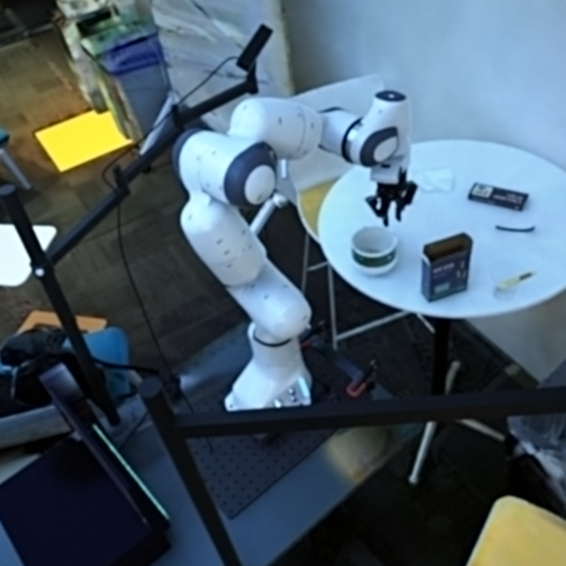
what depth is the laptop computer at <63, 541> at About 1.29 m
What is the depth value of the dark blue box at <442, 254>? About 1.53 m
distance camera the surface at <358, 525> About 2.27 m
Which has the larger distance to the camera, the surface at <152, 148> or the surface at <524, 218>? The surface at <524, 218>
